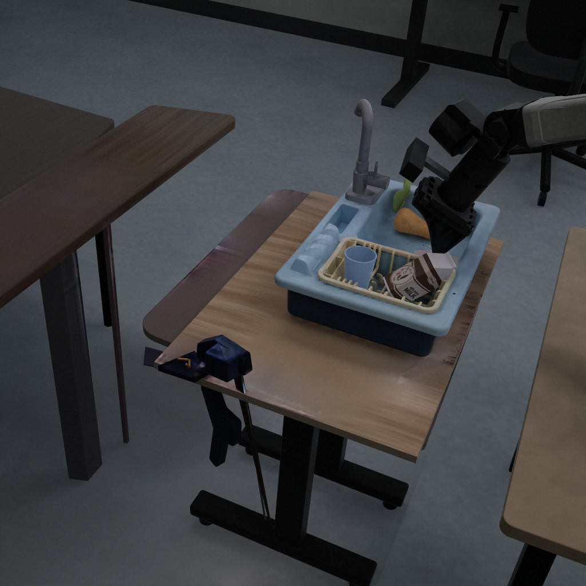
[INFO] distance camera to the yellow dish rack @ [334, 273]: 112.1 centimetres
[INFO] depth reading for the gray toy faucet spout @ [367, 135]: 125.5 centimetres
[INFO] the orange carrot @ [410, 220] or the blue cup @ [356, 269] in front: the blue cup
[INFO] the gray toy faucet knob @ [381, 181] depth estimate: 128.5 centimetres
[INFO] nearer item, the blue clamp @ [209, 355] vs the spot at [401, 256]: the blue clamp @ [209, 355]
